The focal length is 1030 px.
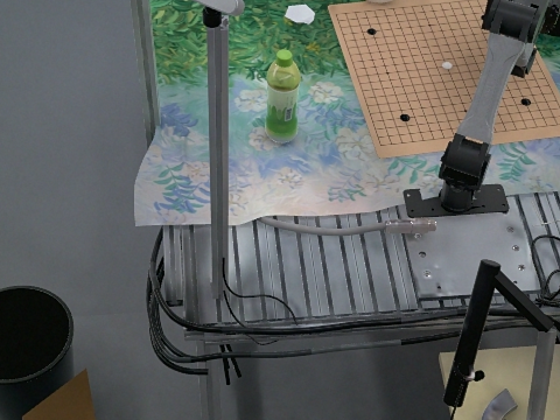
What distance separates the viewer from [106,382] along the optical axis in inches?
102.01

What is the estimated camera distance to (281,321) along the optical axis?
1831 millimetres

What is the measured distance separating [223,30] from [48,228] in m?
1.659

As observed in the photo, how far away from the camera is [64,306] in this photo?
2385 millimetres

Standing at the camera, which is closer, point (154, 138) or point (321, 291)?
point (321, 291)

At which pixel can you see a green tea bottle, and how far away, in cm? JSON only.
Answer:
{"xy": [287, 125], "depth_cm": 205.9}

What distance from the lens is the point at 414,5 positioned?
2.394 metres

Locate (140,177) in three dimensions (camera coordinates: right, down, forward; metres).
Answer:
(-0.269, -0.062, 1.994)

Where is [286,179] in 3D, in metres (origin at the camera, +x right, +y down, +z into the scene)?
(0.013, -0.061, 2.036)

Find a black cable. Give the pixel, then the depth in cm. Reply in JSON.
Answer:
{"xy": [392, 344], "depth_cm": 181.4}

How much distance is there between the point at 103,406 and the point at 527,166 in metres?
1.195

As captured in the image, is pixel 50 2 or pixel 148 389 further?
pixel 50 2

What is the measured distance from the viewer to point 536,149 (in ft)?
6.905

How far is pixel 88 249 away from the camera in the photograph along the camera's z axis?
2861 millimetres

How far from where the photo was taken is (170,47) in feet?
7.476

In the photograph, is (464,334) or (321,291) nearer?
(464,334)

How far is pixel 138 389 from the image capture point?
2580 mm

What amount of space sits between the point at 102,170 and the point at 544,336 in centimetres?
174.0

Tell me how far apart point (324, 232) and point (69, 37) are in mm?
1803
